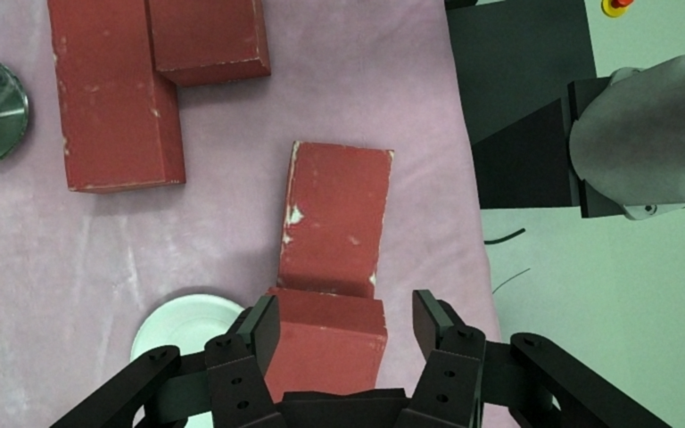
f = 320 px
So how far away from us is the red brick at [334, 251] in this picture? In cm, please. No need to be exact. approximately 36 centimetres
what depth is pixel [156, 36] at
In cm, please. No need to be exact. approximately 36 centimetres
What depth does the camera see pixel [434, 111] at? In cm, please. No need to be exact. approximately 41 centimetres
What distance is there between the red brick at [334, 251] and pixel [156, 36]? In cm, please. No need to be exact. approximately 31 centimetres
